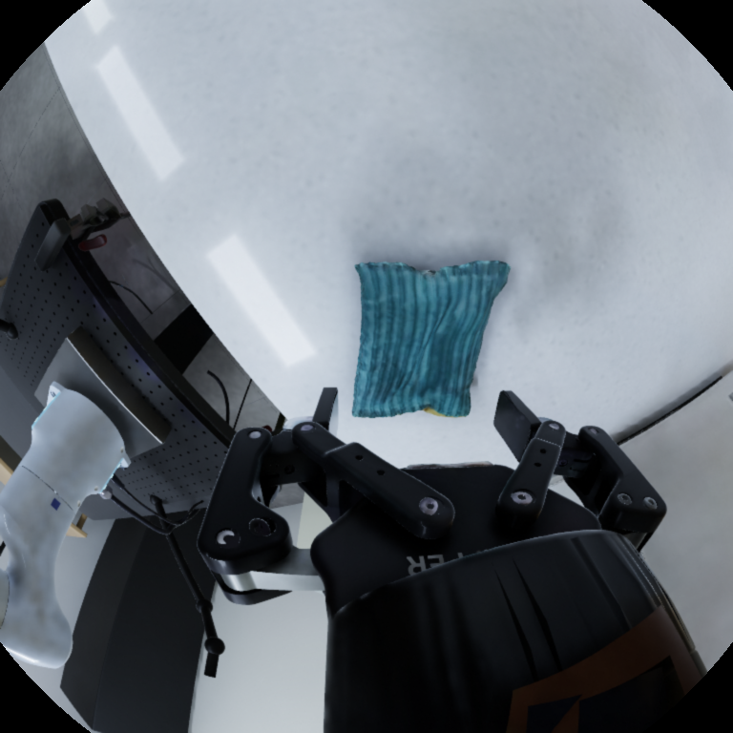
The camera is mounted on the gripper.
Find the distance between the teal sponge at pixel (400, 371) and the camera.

18.9 cm

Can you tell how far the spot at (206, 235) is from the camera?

15.7 cm

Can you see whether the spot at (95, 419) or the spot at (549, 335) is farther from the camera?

the spot at (95, 419)

